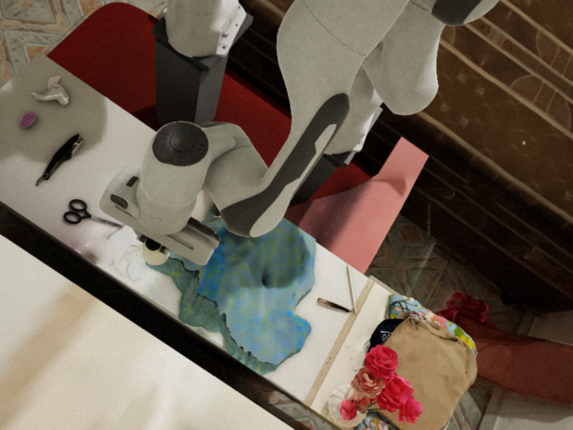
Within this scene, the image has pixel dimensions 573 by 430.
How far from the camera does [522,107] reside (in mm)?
1657

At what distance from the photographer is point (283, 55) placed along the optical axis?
0.57 meters

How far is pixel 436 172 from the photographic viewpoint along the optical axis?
1.69 m

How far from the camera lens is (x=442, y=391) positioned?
1.01 m

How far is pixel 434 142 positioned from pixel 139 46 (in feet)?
3.53

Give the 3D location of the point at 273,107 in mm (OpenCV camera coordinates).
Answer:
(-48, -396, 1726)

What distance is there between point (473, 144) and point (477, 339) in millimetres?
966

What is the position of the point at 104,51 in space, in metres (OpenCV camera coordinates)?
(-0.628, -0.564, 1.618)

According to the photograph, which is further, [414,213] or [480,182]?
[414,213]

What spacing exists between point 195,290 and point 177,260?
7.5cm

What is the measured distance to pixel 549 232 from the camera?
5.335 ft

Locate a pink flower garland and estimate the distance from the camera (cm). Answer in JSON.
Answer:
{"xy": [461, 303], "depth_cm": 217.8}

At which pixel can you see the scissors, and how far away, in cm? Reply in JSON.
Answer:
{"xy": [77, 222], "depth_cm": 100.1}

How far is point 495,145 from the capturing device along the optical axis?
1579 millimetres

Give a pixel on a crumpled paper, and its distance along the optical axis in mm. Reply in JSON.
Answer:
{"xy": [54, 89], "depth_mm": 1051}

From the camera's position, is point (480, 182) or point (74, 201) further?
point (480, 182)

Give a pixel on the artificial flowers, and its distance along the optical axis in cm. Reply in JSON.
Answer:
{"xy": [363, 390], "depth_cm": 85.3}

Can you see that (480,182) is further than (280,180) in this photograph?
Yes

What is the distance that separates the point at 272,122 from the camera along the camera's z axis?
170.3 centimetres

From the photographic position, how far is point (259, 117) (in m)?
1.69

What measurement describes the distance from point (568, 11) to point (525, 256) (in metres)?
0.98
